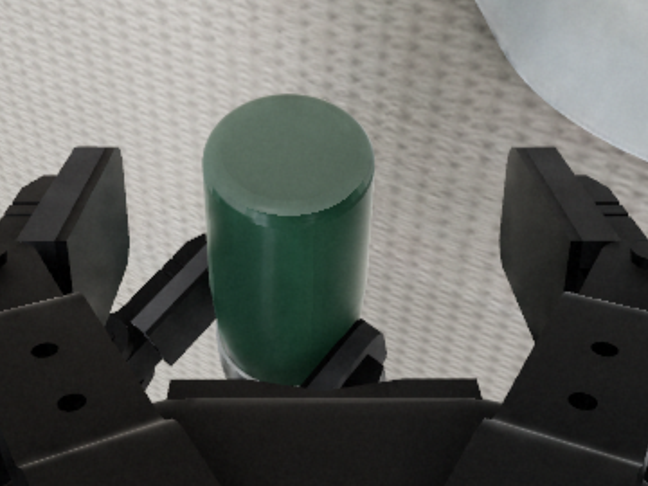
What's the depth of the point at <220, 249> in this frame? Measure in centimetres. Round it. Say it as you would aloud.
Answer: twenty centimetres
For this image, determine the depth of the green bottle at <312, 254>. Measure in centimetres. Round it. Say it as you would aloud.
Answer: nineteen centimetres
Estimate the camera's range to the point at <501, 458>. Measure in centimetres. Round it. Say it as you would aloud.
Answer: seven centimetres
